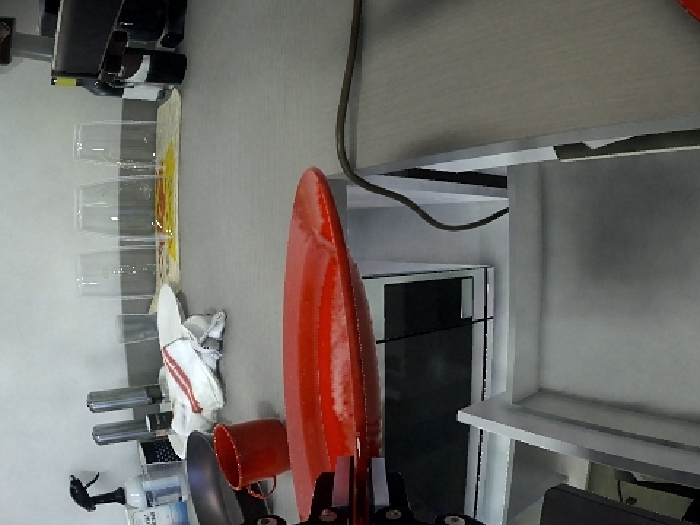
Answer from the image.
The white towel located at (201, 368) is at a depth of seven hundred sixty millimetres.
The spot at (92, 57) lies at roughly one hundred ninety millimetres from the camera.
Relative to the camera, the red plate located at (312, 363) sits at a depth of three hundred sixty-nine millimetres.
